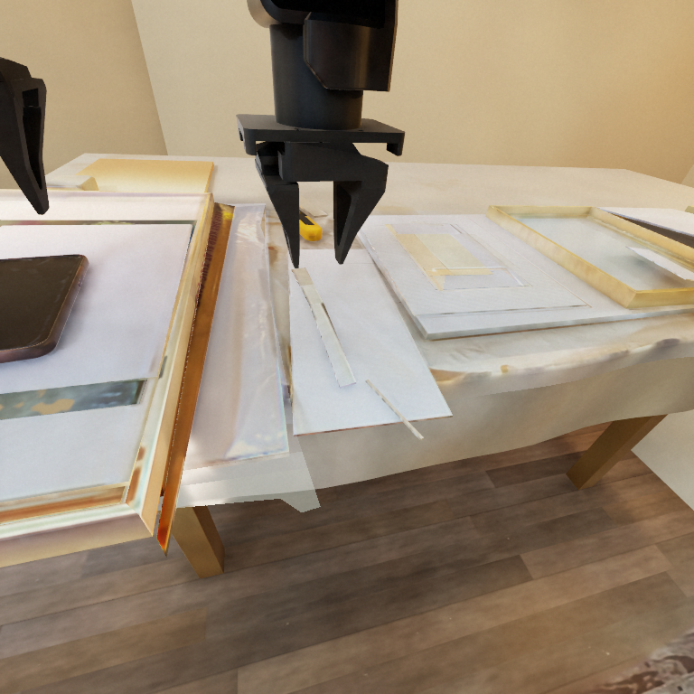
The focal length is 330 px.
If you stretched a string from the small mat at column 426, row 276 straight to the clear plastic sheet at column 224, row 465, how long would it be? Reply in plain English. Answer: Between the small mat at column 426, row 276 and the clear plastic sheet at column 224, row 465, the distance is 28.4 centimeters.
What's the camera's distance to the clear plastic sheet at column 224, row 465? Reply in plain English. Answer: Measured from the camera, the clear plastic sheet at column 224, row 465 is 18.3 centimeters away.
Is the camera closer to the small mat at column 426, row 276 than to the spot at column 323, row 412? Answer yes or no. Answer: No
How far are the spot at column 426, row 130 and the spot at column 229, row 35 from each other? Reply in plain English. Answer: The distance of the spot at column 426, row 130 from the spot at column 229, row 35 is about 64.1 centimeters.
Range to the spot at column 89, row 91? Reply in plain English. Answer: The camera is separated from the spot at column 89, row 91 by 82.1 centimeters.
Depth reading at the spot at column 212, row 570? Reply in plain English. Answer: The range from the camera to the spot at column 212, row 570 is 84.3 centimeters.
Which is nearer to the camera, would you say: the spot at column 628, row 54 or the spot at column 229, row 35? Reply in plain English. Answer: Measured from the camera, the closer of the spot at column 628, row 54 and the spot at column 229, row 35 is the spot at column 229, row 35.
